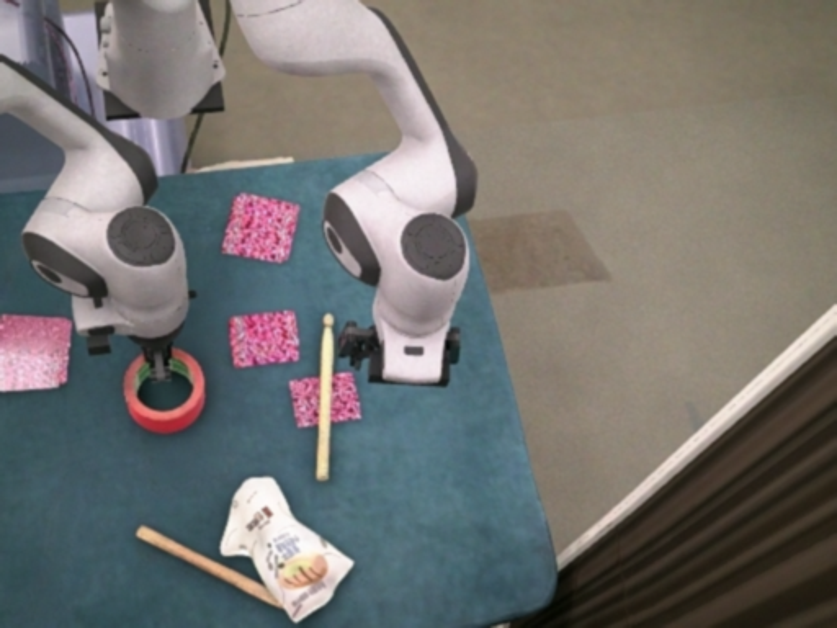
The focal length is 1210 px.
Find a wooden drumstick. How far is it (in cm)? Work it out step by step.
Pixel: (250, 587)
Edges: (137, 529), (276, 599)
Span in the image = sqrt((276 - 137)**2 + (599 - 529)**2) = 156 px
True span ~ 19.2 cm
Distance from the camera = focal length * true span / span in the image = 1210 * 19.2 / 156 = 148.9 cm
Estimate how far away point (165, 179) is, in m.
1.722
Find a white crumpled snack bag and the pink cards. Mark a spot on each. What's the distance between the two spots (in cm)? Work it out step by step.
White crumpled snack bag: pixel (308, 568), depth ~ 149.1 cm
Pink cards: pixel (277, 342), depth ~ 164.1 cm
Gap in the image plane ~ 28.0 cm
Depth gap = 164.1 - 149.1 = 15.0 cm
Total distance = sqrt(gap in the image plane**2 + depth gap**2) = sqrt(28.0**2 + 15.0**2) = 31.8 cm
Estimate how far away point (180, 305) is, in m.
1.377
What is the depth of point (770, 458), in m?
1.025
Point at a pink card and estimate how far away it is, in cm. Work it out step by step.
Pixel: (303, 408)
Edges: (304, 379), (310, 418)
Span in the image = sqrt((310 - 304)**2 + (418 - 379)**2) = 39 px
True span ~ 5.4 cm
Distance from the camera = focal length * true span / span in the image = 1210 * 5.4 / 39 = 167.5 cm
